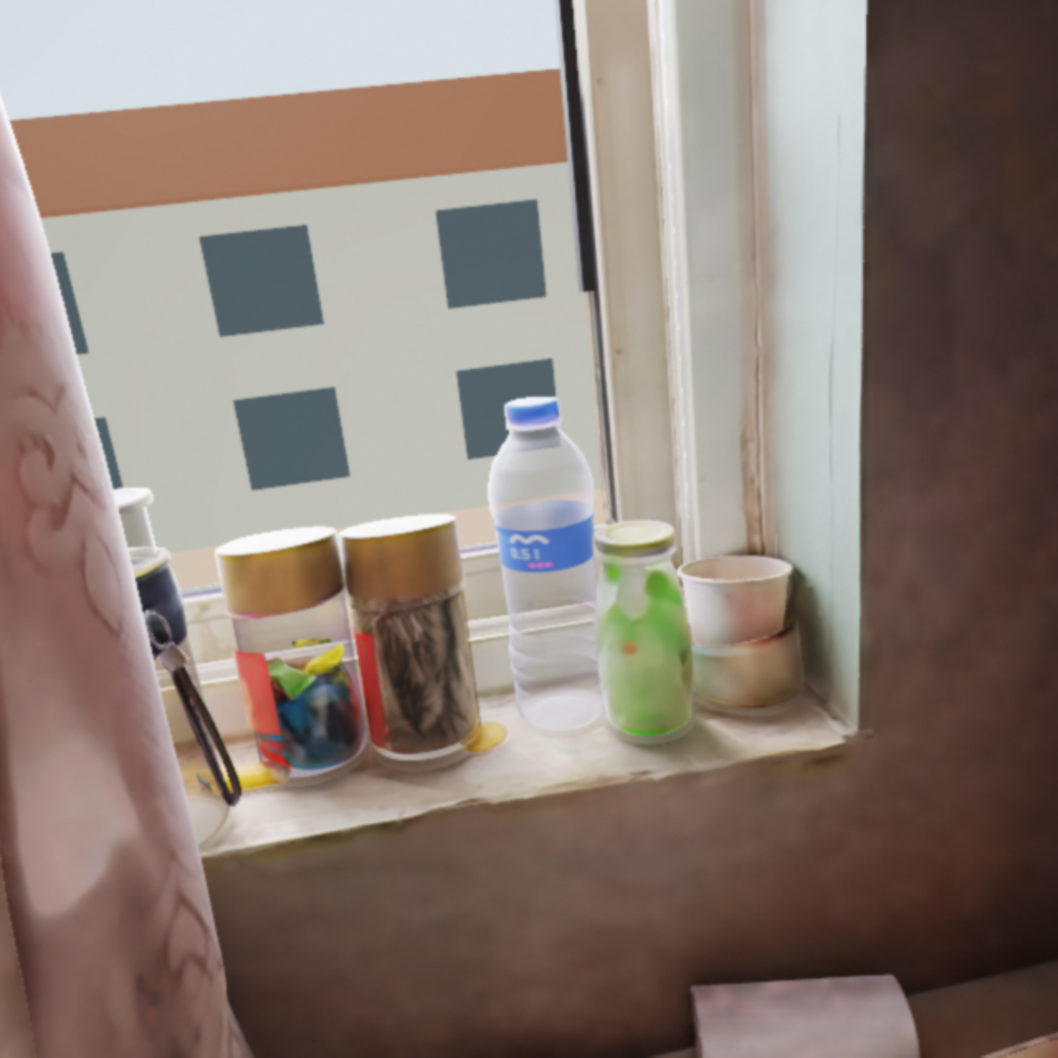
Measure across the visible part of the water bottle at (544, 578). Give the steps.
Actual size ≈ 21.4 cm
Endpoints: (535, 396), (553, 730)
Apparent size = √((553 − 535)² + (730 − 396)²) = 334 px
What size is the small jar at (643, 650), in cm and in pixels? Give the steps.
Actual size ≈ 13.4 cm
Endpoints: (641, 520), (645, 735)
Apparent size = √((645 − 641)² + (735 − 520)²) = 215 px
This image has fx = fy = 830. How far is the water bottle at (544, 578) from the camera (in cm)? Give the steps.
Distance from the camera = focal length × actual size / apparent size = 830 × 21.4 / 334 = 53.2 cm
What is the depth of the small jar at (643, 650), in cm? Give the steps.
Distance from the camera = focal length × actual size / apparent size = 830 × 13.4 / 215 = 51.7 cm
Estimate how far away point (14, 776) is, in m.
0.332
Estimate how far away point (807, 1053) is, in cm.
48.4
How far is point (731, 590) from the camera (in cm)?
53.5
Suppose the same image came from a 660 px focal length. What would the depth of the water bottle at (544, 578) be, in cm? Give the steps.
Distance from the camera = focal length × actual size / apparent size = 660 × 21.4 / 334 = 42.3 cm
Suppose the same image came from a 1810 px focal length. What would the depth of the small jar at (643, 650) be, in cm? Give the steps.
Distance from the camera = focal length × actual size / apparent size = 1810 × 13.4 / 215 = 112.8 cm
